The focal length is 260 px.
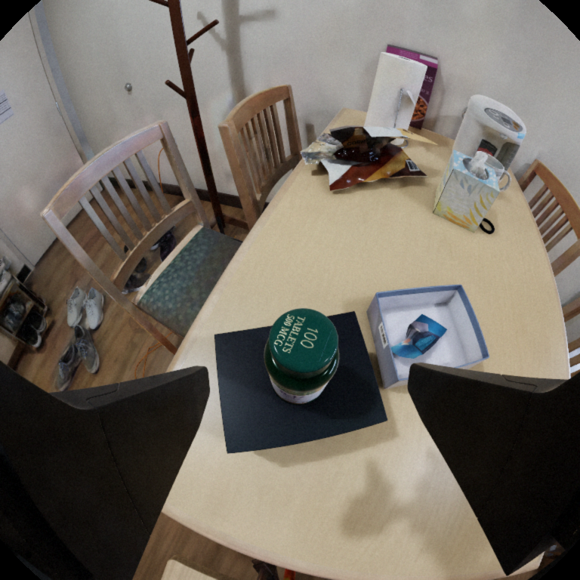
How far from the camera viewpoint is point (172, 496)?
0.812 ft

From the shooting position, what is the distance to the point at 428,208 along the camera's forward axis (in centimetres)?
53.7

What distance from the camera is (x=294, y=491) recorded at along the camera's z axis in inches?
10.28

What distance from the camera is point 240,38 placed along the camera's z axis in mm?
745

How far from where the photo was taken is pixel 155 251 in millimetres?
1478

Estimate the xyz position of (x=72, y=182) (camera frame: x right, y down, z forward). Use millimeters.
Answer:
(-563, -279, 479)

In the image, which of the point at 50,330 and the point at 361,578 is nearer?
the point at 361,578

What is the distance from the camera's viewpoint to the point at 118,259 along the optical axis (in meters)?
1.451

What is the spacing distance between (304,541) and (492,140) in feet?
3.316

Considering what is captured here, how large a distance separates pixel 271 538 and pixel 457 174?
0.685m

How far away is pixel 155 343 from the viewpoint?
1161 millimetres

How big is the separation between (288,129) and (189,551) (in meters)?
1.817

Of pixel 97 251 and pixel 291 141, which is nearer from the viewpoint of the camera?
pixel 291 141

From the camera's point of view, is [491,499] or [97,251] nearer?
[491,499]

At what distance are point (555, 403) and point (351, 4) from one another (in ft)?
3.819

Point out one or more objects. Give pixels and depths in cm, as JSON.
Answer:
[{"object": "chair", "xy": [183, 279], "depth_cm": 77.7}, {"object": "shoe rack", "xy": [26, 303], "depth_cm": 108.1}]

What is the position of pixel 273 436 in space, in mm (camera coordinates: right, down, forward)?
(-15, 130, 208)

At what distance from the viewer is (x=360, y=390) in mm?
230
